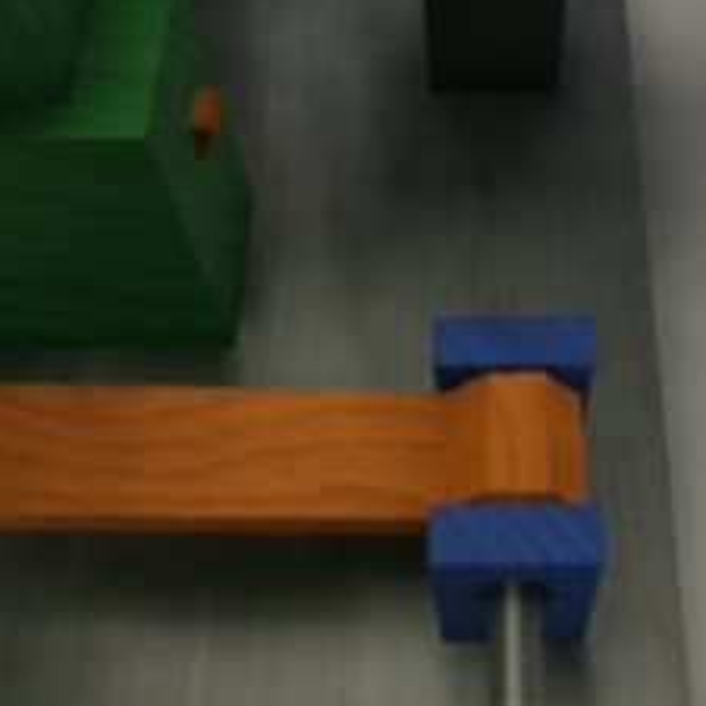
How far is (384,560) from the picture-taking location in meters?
0.140

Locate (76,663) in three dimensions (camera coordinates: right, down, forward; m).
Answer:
(-0.038, 0.043, 0.138)

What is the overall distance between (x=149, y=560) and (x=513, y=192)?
0.087 metres

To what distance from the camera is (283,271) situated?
172 mm

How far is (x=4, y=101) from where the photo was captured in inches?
5.18

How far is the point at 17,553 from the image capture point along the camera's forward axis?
0.488 feet

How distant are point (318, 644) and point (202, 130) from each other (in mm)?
73

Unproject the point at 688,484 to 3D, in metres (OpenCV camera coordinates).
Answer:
(0.053, 0.021, 0.149)

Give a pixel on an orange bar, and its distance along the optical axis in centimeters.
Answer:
(61, 469), 12.5 centimeters

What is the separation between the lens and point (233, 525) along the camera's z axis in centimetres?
12.2

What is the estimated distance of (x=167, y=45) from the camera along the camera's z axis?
0.137 meters

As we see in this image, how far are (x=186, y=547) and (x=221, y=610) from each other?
1.1 cm

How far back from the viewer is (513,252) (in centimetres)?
16.8

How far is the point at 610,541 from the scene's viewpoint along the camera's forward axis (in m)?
0.137
